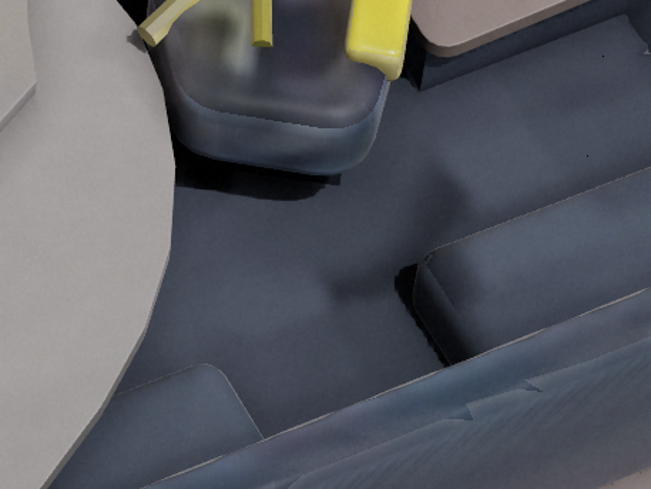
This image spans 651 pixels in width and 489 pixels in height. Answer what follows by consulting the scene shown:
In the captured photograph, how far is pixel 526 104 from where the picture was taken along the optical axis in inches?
23.62

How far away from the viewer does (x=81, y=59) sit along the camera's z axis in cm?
56.8

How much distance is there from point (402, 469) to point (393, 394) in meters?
0.011

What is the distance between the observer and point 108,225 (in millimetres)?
550

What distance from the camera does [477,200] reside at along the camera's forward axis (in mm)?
588

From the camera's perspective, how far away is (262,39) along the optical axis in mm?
563

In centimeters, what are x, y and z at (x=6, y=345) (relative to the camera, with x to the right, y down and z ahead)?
(-4.5, 1.4, 53.6)

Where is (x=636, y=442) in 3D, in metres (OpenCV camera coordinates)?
(0.045, 0.029, 0.552)

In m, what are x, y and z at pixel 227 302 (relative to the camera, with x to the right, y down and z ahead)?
(-0.015, 0.009, 0.572)

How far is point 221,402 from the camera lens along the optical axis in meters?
0.544

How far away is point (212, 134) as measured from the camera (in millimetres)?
563

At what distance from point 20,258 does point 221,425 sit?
37mm

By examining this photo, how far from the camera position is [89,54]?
56.8 cm

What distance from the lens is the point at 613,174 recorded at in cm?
59.3
